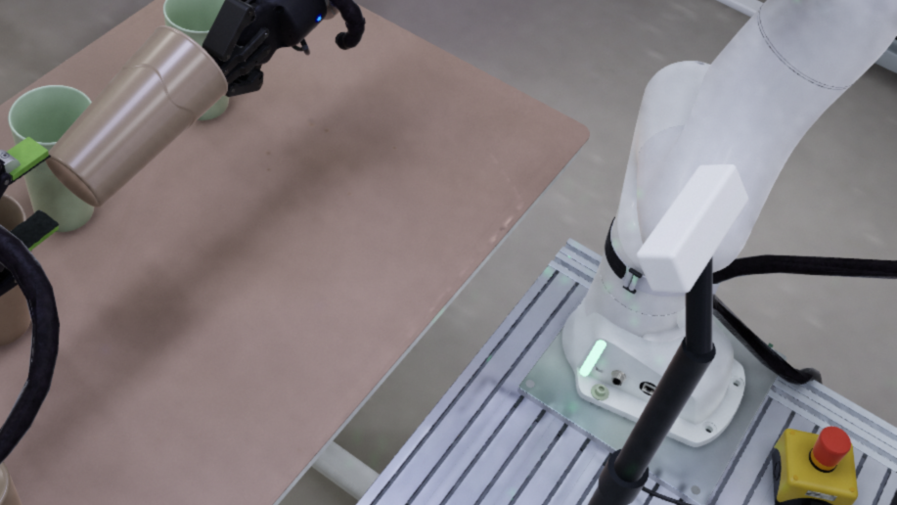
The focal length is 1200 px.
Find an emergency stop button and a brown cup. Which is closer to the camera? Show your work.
Emergency stop button: at (806, 479), depth ≈ 132.7 cm
Brown cup: at (172, 72), depth ≈ 108.1 cm
Compare the depths: 108.1 < 132.7
Answer: brown cup
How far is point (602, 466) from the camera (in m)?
1.385
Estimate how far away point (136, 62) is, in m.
1.089
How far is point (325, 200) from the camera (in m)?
1.447
